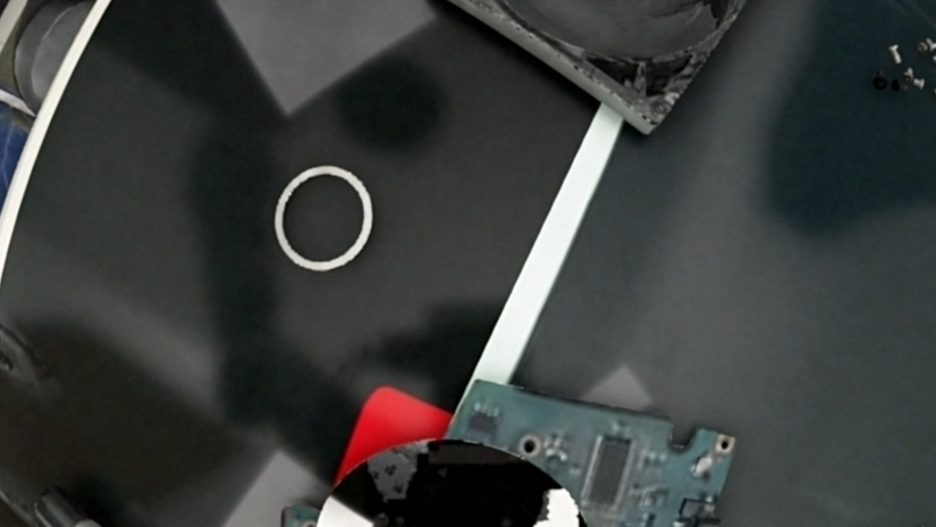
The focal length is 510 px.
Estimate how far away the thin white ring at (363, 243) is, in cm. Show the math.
True span ≈ 2.3 cm
Opposite edges: (325, 166), (325, 270)
Span in the image = 270 - 166 = 104 px
Distance from the camera = focal length × true span / span in the image = 510 × 2.3 / 104 = 11.3 cm
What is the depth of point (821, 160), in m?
0.11
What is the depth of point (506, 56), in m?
0.12
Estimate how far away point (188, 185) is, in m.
0.11
